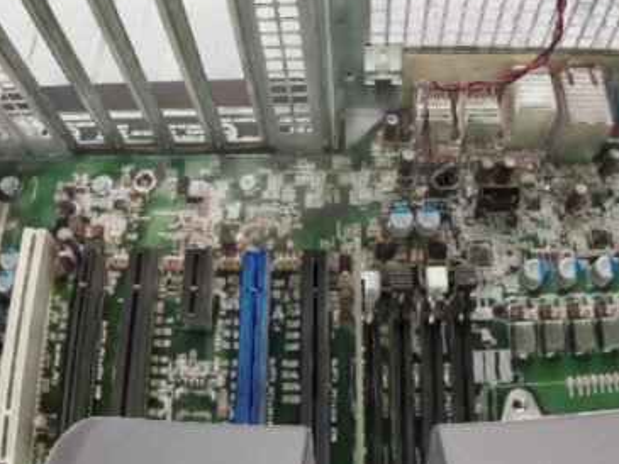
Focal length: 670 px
In this picture, how far from the camera is pixel (161, 58) (centimeters)? Tell me briefly. From where the picture was taken, pixel (161, 58) is about 30.3 cm away.
In this picture, how far from the camera is pixel (144, 173) (centimeters)? Tell me briefly. From where the picture was taken, pixel (144, 173) is about 25.4 cm away.
In this picture, how far from the camera is pixel (601, 442) (centimeters)? Tell me briefly. From where the picture was taken, pixel (601, 442) is about 4.5 cm away.
In this picture, how far from the camera is pixel (541, 112) (centimeters)? Tell me briefly. From where the picture was taken, pixel (541, 112) is about 22.3 cm away.
